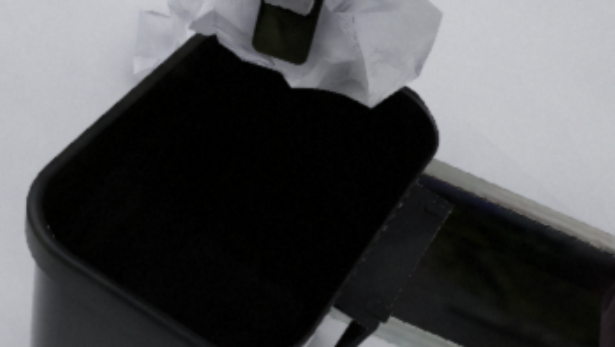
In terms of depth, which comes first from the camera: the black landfill bin at column 159, row 231 or the spot at column 155, row 83?
The spot at column 155, row 83
In terms of depth, which comes first from the camera: the spot at column 159, row 25 or the spot at column 325, row 159?
The spot at column 325, row 159
In terms of depth, which comes first from the camera: the spot at column 342, row 16 or the spot at column 524, row 134?
The spot at column 342, row 16
Report the depth value at the spot at column 504, row 173.
735 millimeters
Please determine how far apart the spot at column 155, row 83 and the spot at column 524, row 134 are.
390 millimeters
What's the distance to the spot at column 540, row 228 from the camera position?
713 millimeters
